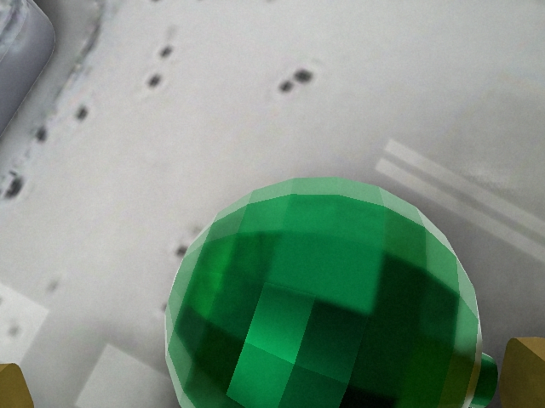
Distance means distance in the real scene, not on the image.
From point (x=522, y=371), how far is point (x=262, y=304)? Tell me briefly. Best guess: 49 millimetres.
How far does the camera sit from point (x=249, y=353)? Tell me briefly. 66 millimetres from the camera.
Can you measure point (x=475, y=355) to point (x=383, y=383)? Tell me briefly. Close to 18 millimetres.
